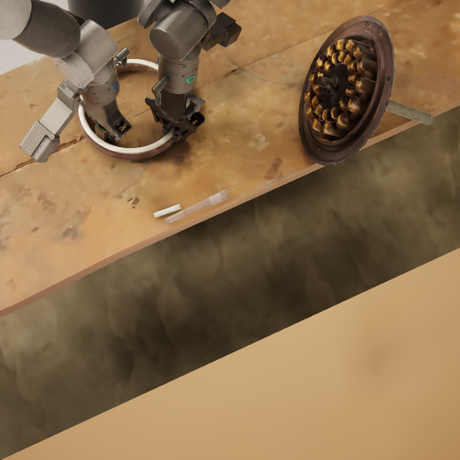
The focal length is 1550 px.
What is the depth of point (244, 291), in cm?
277.8
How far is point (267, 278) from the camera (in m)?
2.79
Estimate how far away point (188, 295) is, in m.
2.77
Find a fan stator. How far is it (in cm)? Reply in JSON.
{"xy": [353, 103], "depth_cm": 219.0}
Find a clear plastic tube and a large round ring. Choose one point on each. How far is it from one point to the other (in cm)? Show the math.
Clear plastic tube: at (178, 215), depth ≈ 226.6 cm
Large round ring: at (87, 131), depth ≈ 230.0 cm
Offset across the image ≈ 18.6 cm
Depth offset = 230.0 − 226.6 = 3.4 cm
Distance = √(offset across the image² + depth offset²) = √(18.6² + 3.4²) = 18.9 cm
